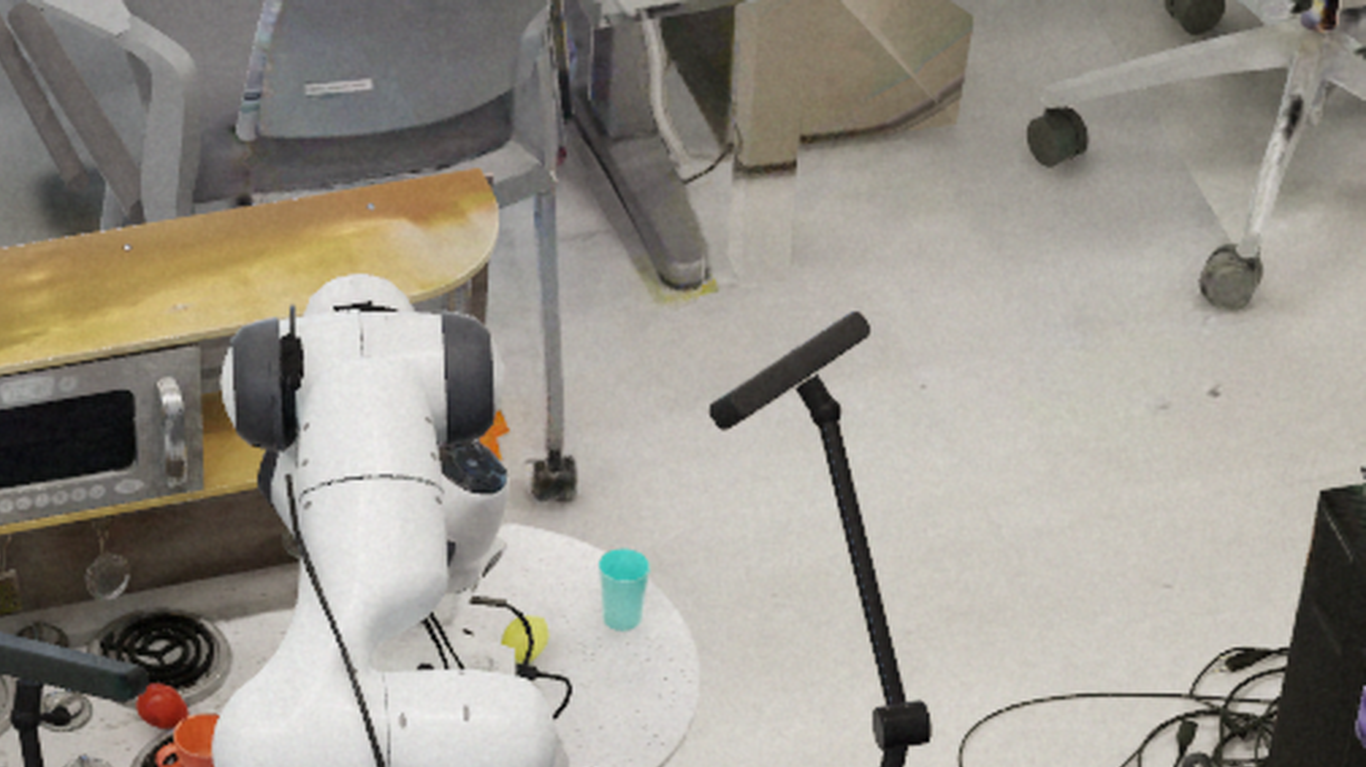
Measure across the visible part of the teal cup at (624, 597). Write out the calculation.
True size ≈ 7.9 cm
Endpoints: (624, 547), (624, 631)
Apparent size = 631 − 547 = 84 px
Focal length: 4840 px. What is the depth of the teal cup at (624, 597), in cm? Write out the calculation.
Depth = focal length × true size ÷ apparent size = 4840 × 7.9 ÷ 84 = 455.2 cm
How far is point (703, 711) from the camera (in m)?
5.31
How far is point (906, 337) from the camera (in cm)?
582.1
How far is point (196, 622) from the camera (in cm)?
452.3
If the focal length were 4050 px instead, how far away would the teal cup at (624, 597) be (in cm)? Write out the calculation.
Depth = focal length × true size ÷ apparent size = 4050 × 7.9 ÷ 84 = 380.9 cm
